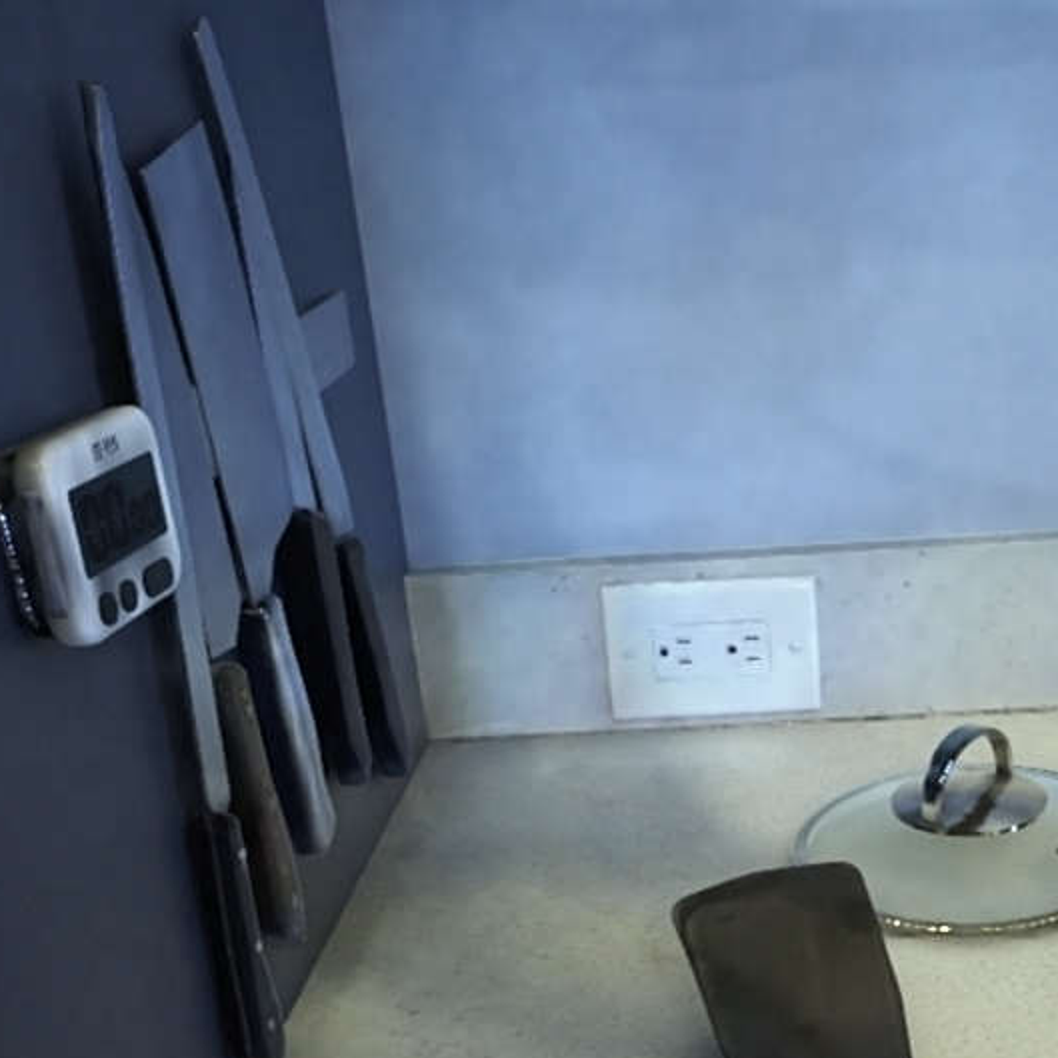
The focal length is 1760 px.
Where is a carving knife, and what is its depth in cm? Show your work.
Position in the image: (333, 707)
Edge pixels: (255, 244), (349, 785)
Size in the image = √((349 - 255)² + (785 - 244)²) = 549 px
Actual size ≈ 24.7 cm
Depth = focal length · actual size / size in the image = 1760 · 24.7 / 549 = 79.2 cm
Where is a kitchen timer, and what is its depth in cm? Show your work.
Position in the image: (83, 571)
Edge pixels: (60, 428), (118, 627)
Size in the image = √((118 - 60)² + (627 - 428)²) = 207 px
Actual size ≈ 6.3 cm
Depth = focal length · actual size / size in the image = 1760 · 6.3 / 207 = 53.6 cm
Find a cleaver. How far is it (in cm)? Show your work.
Position in the image: (189, 169)
Edge pixels: (174, 140), (327, 849)
Size in the image = √((327 - 174)² + (849 - 140)²) = 725 px
Actual size ≈ 29.7 cm
Depth = focal length · actual size / size in the image = 1760 · 29.7 / 725 = 72.1 cm
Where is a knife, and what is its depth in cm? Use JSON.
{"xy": [221, 855], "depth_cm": 65.7}
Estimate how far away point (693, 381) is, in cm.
97.2
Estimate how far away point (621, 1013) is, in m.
0.753
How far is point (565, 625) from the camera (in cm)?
100.9
